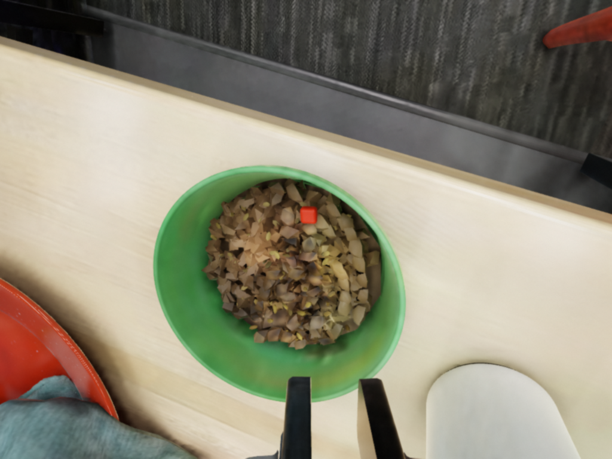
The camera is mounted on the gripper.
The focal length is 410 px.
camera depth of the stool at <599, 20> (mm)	691
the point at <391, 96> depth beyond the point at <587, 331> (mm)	902
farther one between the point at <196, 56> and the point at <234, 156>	point at <196, 56>
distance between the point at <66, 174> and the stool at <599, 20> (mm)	834
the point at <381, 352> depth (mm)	187
